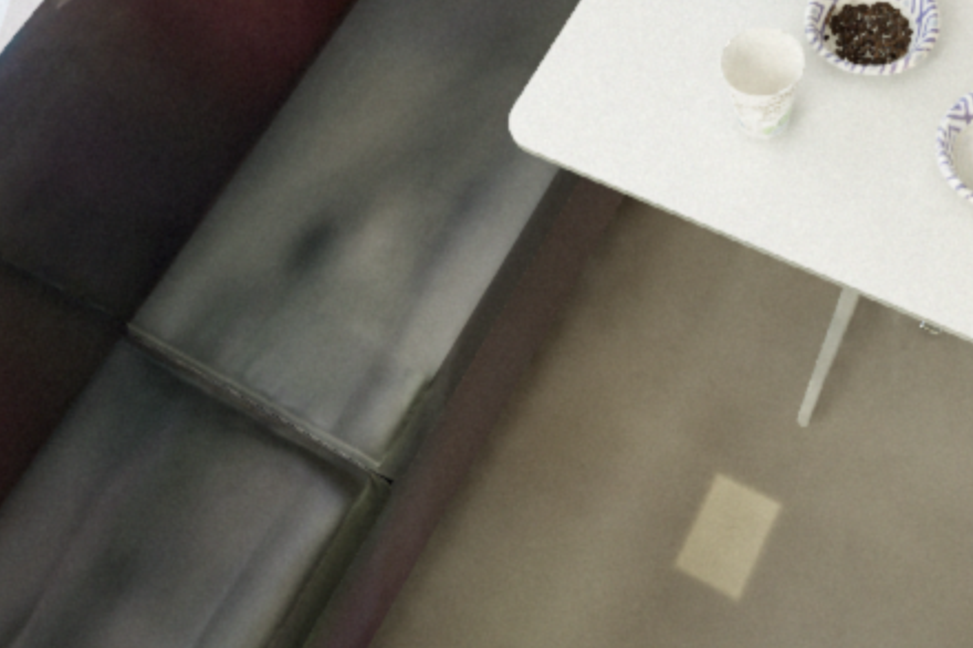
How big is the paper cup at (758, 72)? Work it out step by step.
Actual span ≈ 12.5 cm
Opposite edges: (740, 130), (773, 26)
Span in the image = √((773 − 740)² + (130 − 26)²) = 109 px
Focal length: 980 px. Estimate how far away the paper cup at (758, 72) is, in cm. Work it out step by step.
Distance from the camera = focal length × actual span / span in the image = 980 × 12.5 / 109 = 112.4 cm
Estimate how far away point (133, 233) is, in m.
1.401
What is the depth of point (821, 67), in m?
1.141
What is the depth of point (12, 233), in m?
1.246
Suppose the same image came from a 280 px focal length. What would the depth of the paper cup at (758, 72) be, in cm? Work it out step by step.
Distance from the camera = focal length × actual span / span in the image = 280 × 12.5 / 109 = 32.1 cm
